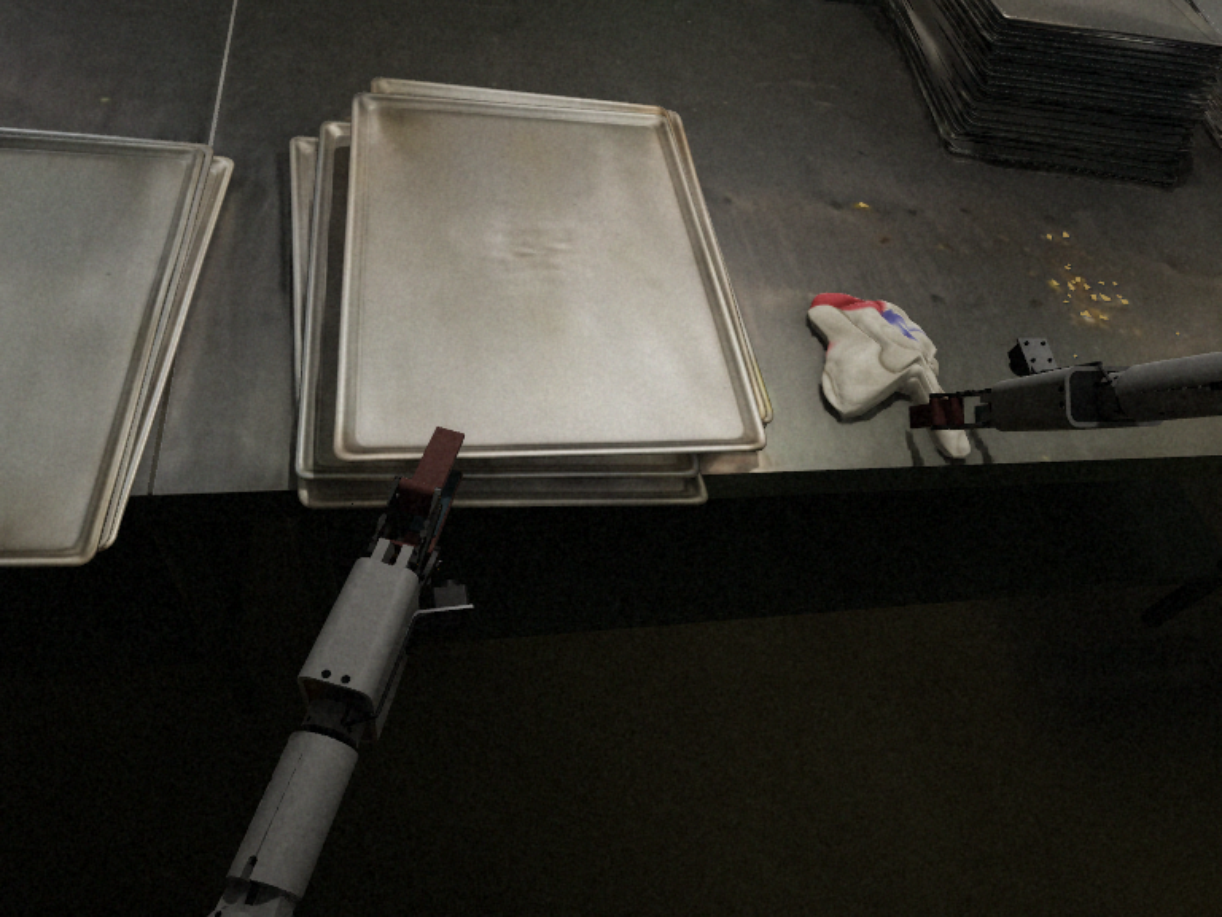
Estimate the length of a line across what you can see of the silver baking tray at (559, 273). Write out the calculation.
Actual span ≈ 33.3 cm
Edge pixels: (342, 277), (718, 277)
Span in pixels = 718 − 342 = 376 px
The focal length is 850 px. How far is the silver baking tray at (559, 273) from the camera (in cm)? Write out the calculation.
Distance = focal length × actual span ÷ span in pixels = 850 × 33.3 ÷ 376 = 75.3 cm
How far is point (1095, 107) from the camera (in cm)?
110.7
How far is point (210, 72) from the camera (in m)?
0.94
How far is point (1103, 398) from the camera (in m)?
0.60
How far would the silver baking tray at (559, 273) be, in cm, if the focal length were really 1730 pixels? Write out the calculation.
Distance = focal length × actual span ÷ span in pixels = 1730 × 33.3 ÷ 376 = 153.2 cm
